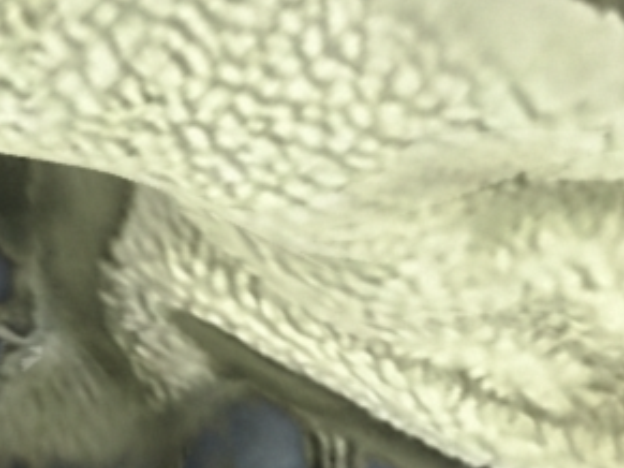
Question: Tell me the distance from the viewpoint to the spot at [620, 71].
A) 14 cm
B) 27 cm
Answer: B

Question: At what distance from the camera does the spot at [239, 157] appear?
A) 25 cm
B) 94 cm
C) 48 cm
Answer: A

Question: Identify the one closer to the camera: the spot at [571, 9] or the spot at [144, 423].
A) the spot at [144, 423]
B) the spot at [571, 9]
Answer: B

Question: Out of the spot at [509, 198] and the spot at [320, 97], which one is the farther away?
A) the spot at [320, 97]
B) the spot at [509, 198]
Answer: B

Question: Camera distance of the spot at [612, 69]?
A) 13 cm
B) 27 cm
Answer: B

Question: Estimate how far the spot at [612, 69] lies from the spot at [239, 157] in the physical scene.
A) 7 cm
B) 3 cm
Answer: A

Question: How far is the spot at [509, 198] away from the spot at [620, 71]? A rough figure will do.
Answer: 3 cm.

